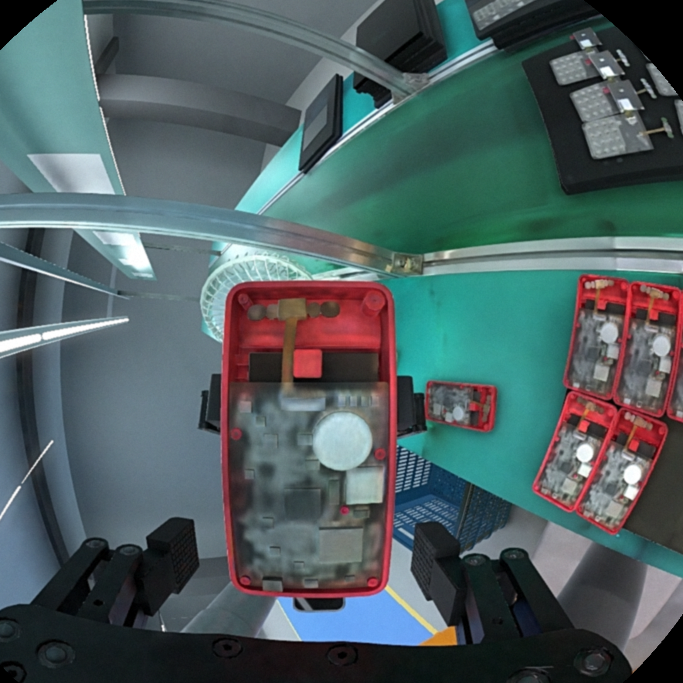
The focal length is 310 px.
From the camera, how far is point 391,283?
58.4 cm

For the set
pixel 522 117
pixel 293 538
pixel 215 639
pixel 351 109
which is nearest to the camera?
pixel 215 639

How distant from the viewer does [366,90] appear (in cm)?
59.3

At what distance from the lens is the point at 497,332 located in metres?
0.384

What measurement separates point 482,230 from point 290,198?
0.923 m

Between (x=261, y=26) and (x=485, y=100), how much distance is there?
43.6cm

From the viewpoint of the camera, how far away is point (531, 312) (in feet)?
1.117

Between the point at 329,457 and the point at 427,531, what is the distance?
0.139 ft

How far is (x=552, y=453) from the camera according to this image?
0.887 ft

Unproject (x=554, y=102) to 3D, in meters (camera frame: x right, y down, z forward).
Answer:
(0.294, -0.327, 0.254)

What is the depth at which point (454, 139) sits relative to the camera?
0.455m

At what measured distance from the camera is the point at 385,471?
4.06 inches

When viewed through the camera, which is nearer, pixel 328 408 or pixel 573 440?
pixel 328 408

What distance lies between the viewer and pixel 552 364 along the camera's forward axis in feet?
1.016

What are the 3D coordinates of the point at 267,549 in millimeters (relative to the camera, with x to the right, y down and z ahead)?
(-27, 78, 94)

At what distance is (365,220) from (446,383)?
1.434ft

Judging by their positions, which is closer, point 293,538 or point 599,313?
point 293,538
